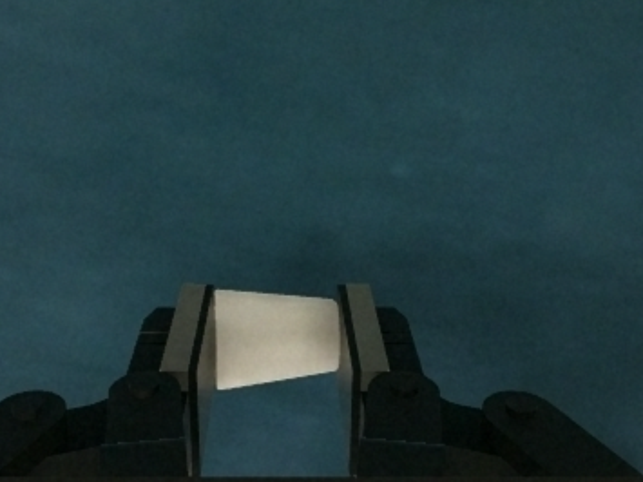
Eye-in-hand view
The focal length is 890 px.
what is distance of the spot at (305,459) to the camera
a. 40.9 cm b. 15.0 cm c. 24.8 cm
c
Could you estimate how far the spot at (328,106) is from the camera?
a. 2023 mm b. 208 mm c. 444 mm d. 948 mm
b
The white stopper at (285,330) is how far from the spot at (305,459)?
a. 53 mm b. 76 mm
b
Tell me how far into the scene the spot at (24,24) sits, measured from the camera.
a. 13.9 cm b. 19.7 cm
b
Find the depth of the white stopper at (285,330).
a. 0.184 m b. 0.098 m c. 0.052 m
a
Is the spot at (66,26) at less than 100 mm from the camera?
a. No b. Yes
a
